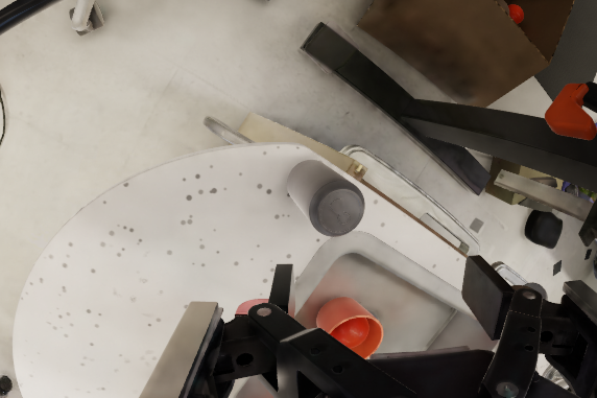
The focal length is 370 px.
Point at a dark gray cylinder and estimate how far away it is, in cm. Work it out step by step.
Location: (327, 194)
Edge pixels: (305, 216), (344, 177)
Apparent size = sqrt((344 - 305)**2 + (216 - 177)**2) = 55 px
Real size ~ 2.5 cm
Distance = focal length * real size / apparent size = 370 * 2.5 / 55 = 16.8 cm
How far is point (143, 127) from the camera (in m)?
0.679
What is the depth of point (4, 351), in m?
0.771
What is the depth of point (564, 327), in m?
0.101
